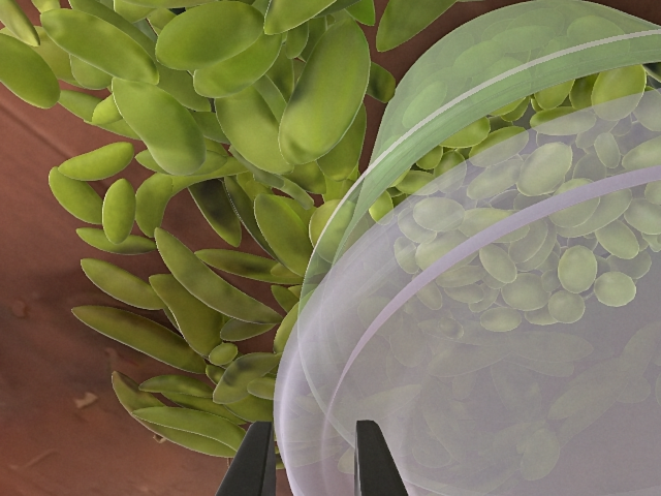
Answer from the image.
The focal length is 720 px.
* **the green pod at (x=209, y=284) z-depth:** 19 cm
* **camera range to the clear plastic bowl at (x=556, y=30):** 13 cm
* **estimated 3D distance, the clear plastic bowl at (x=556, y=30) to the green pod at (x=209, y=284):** 11 cm
